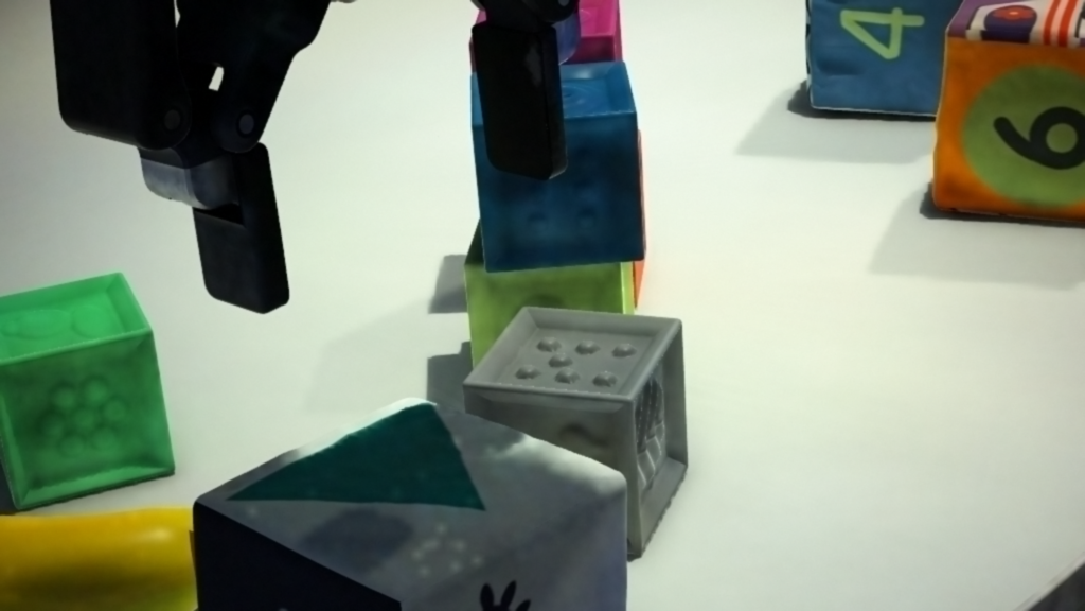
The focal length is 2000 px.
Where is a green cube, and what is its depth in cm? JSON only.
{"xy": [89, 352], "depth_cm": 64.6}
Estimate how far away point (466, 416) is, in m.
0.525
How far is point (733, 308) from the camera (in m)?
0.759
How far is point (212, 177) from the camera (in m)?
0.411
